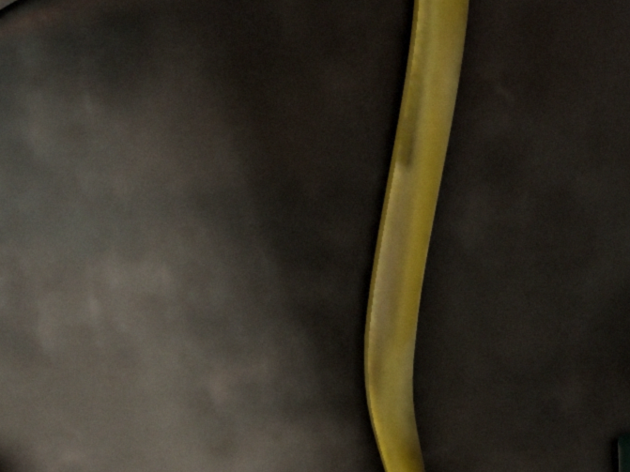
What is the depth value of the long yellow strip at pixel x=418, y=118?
about 19 centimetres
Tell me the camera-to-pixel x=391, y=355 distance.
about 21 centimetres
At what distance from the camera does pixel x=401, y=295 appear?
about 20 centimetres
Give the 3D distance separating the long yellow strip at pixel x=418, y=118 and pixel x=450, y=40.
about 2 centimetres
